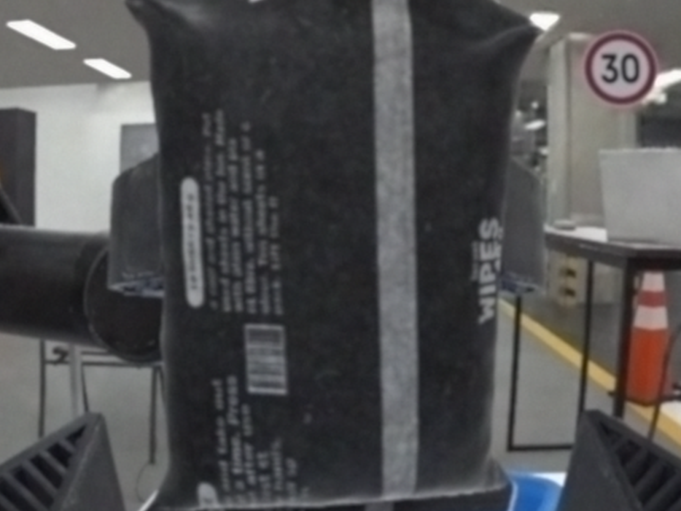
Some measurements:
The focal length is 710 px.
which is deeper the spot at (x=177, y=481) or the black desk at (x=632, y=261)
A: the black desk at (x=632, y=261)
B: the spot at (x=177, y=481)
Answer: A
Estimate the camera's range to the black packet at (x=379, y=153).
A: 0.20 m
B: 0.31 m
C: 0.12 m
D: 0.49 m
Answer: C
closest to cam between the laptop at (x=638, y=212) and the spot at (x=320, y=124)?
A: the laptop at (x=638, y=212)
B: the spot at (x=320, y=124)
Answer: B
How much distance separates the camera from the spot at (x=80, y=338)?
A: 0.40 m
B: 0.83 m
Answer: A
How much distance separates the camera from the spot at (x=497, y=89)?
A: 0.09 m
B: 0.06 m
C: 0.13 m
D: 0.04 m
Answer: C
